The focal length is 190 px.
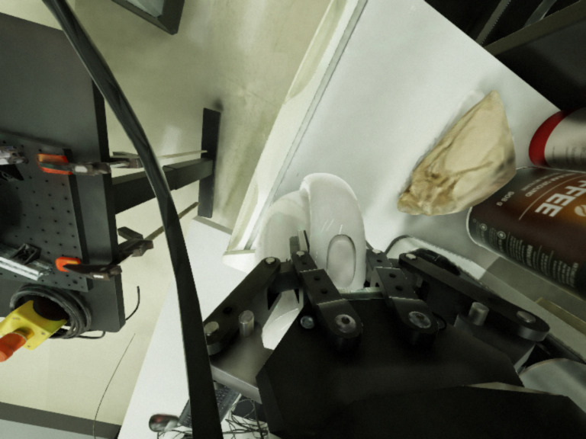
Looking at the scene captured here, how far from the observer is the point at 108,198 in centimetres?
36.5

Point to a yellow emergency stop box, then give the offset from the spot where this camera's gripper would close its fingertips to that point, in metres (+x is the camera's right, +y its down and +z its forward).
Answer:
(40,319), offset (-0.539, 0.186, 0.227)

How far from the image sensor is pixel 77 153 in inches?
12.91

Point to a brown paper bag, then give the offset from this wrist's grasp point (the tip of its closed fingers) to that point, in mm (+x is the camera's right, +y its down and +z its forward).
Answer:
(481, 136), offset (219, -126, 87)

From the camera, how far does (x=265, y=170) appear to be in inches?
12.68

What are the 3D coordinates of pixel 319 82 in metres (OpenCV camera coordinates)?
(0.038, -0.196, 0.278)

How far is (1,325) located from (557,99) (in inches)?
42.19

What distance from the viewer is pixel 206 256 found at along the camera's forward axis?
0.530 meters

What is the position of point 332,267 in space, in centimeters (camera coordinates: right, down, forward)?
(2.3, 2.8, 11.6)

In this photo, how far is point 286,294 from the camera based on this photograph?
0.144 meters

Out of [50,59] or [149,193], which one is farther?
[149,193]

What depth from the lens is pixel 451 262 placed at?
0.316m

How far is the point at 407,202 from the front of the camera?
1.023ft

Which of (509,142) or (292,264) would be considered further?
(509,142)

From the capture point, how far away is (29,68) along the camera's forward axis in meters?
0.283

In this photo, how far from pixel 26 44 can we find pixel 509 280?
36.56 inches

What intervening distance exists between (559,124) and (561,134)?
0.058 feet

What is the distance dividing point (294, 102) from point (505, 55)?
30.9 centimetres

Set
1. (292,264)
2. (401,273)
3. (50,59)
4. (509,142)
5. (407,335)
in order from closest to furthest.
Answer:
(407,335), (401,273), (292,264), (509,142), (50,59)
